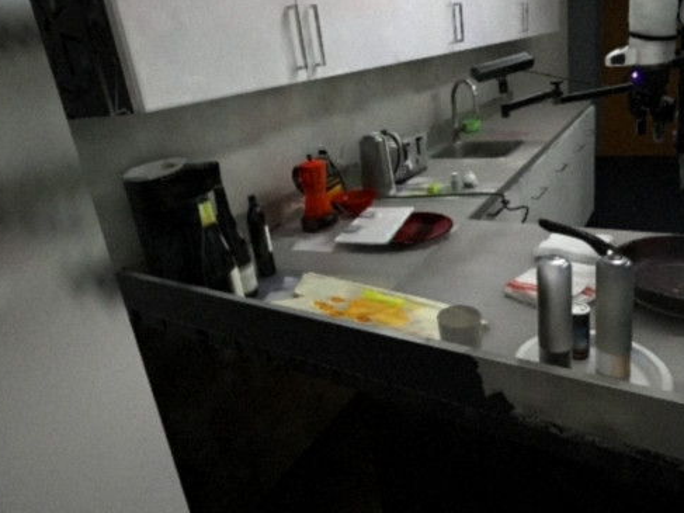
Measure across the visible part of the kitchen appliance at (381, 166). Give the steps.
Physical size: about 25.7 cm
Edges: (379, 131), (384, 197)
Apparent size = sqrt((384 - 379)^2 + (197 - 131)^2) = 66 px
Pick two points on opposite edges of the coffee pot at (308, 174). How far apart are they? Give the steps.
Physical size: about 24.1 cm
Edges: (305, 161), (323, 233)
Apparent size = sqrt((323 - 305)^2 + (233 - 161)^2) = 74 px
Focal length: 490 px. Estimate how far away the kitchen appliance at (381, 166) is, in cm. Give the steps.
Distance from the camera = focal length * physical size / apparent size = 490 * 25.7 / 66 = 190.8 cm
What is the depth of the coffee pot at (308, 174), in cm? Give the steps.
Distance from the camera = focal length * physical size / apparent size = 490 * 24.1 / 74 = 159.6 cm
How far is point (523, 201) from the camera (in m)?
2.165
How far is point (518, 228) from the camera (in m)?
1.435
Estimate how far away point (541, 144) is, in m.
2.436
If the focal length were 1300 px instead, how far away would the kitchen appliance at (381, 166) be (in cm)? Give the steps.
Distance from the camera = focal length * physical size / apparent size = 1300 * 25.7 / 66 = 506.2 cm
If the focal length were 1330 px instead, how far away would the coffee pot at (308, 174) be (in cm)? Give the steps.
Distance from the camera = focal length * physical size / apparent size = 1330 * 24.1 / 74 = 433.1 cm
